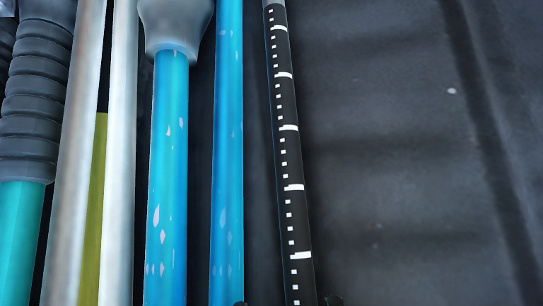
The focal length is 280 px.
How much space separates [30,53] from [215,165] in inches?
4.93

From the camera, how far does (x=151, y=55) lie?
0.147 m

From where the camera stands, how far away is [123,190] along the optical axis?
140 millimetres

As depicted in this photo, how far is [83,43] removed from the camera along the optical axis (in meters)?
0.152

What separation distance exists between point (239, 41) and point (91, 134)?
0.090 meters

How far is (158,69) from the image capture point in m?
0.140

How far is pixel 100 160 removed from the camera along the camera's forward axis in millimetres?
149

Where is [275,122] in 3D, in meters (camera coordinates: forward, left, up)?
(0.135, -0.002, 0.015)

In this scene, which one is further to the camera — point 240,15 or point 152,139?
point 240,15

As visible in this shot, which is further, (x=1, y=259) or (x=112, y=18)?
(x=112, y=18)

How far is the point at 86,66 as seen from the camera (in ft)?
0.493

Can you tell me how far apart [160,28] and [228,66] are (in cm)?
3.7

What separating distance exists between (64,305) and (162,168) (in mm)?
71

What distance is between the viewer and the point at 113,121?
0.149 meters

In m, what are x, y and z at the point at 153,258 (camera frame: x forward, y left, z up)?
(0.116, 0.048, -0.043)

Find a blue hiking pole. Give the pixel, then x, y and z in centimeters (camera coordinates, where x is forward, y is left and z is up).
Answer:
[168,191], at (12.4, 4.5, -1.7)

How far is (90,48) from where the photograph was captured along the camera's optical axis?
0.154 m

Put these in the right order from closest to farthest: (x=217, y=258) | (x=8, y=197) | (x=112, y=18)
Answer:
(x=217, y=258) < (x=8, y=197) < (x=112, y=18)
